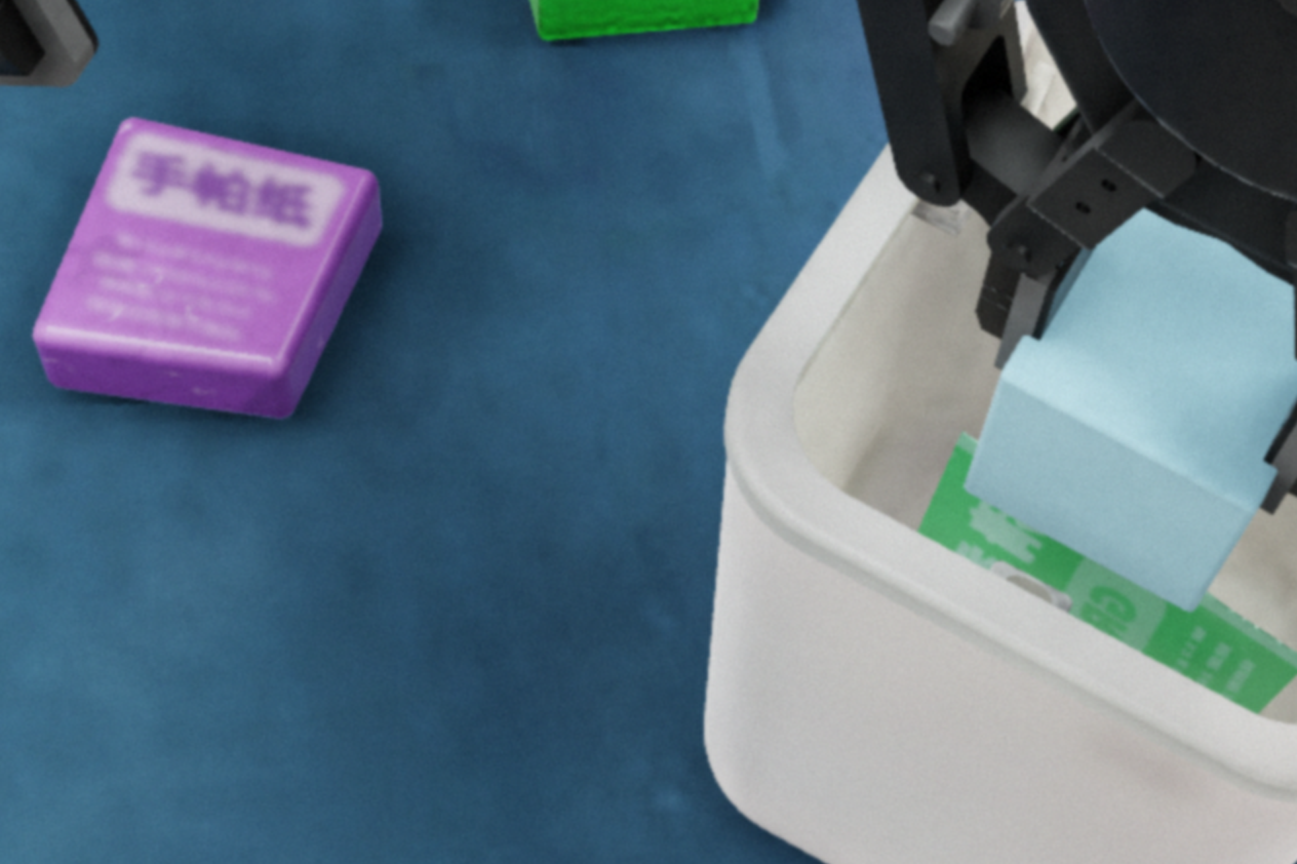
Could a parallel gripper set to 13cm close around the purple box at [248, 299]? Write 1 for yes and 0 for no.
1
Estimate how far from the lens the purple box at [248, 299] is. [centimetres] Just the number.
56.2
